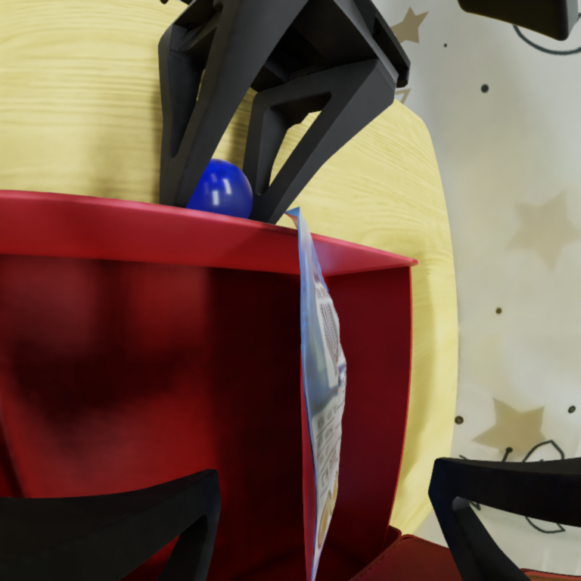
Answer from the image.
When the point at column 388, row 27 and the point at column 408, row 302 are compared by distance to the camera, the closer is the point at column 388, row 27.
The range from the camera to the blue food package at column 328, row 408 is 2.6 inches.
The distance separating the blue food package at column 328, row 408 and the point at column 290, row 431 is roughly 4.1 inches.
